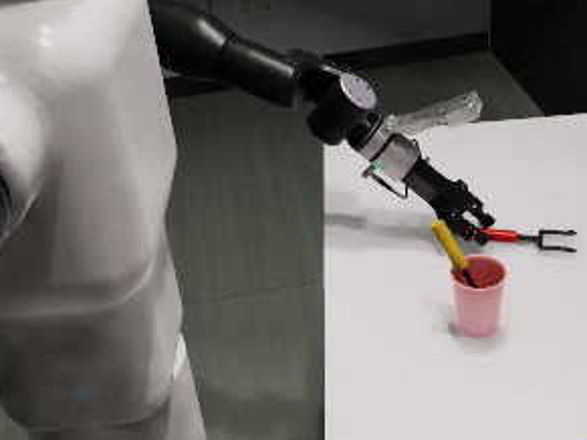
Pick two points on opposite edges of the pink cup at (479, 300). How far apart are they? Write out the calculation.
Real size ~ 10.2 cm
Edges: (479, 254), (479, 339)
Size in pixels = 339 - 254 = 85 px
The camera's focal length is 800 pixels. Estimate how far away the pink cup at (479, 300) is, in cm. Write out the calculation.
Distance = focal length * real size / size in pixels = 800 * 10.2 / 85 = 96.0 cm
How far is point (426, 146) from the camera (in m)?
1.37
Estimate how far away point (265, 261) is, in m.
2.39
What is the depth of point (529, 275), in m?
1.07
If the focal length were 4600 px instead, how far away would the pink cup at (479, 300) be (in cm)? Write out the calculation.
Distance = focal length * real size / size in pixels = 4600 * 10.2 / 85 = 552.0 cm
